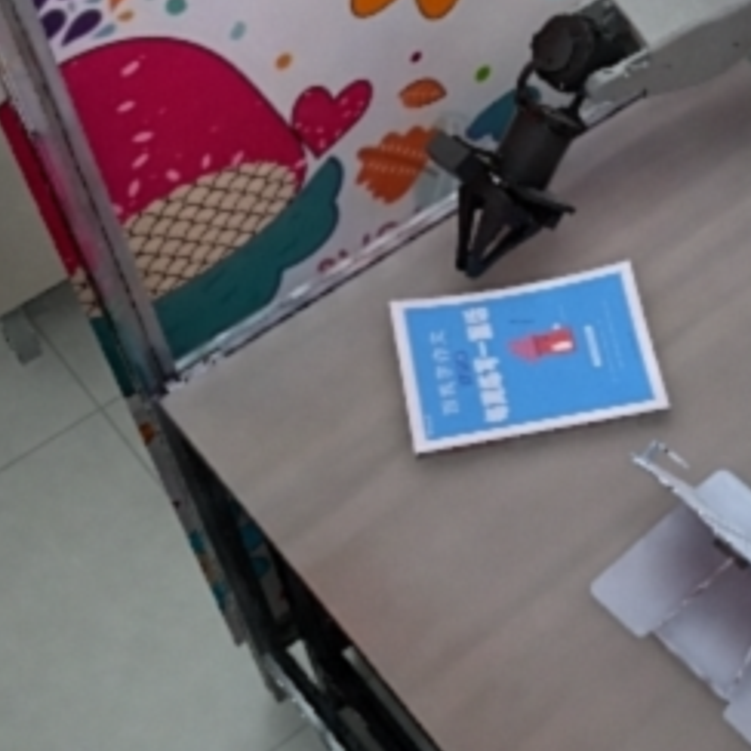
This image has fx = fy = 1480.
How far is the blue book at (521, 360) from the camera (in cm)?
132.0
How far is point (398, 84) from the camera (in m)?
1.361
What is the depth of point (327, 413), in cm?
130.6
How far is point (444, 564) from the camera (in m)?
1.218
